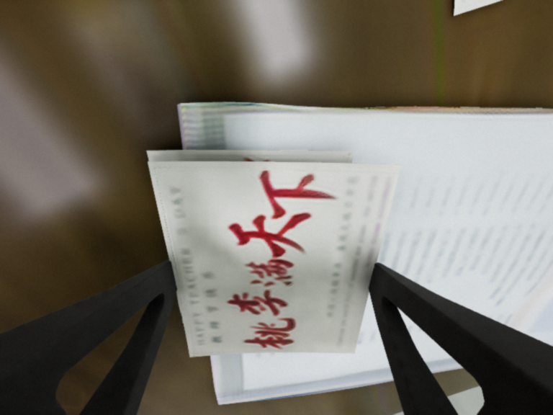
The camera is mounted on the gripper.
The Euclidean distance from the spot at pixel column 545, row 68 to the white greeting card near column 299, row 236 measures 14 cm.
In the real scene, the spot at pixel column 147, row 338 and the spot at pixel column 272, row 290 are separated by 5 cm, point to point.
Measured point to point, the spot at pixel column 387, row 128 and the spot at pixel column 19, row 20 are 15 cm apart.
The white greeting card near column 299, row 236 appears at a camera distance of 10 cm.
Looking at the spot at pixel column 147, row 338 and the spot at pixel column 278, row 161, the one further back is the spot at pixel column 278, row 161.
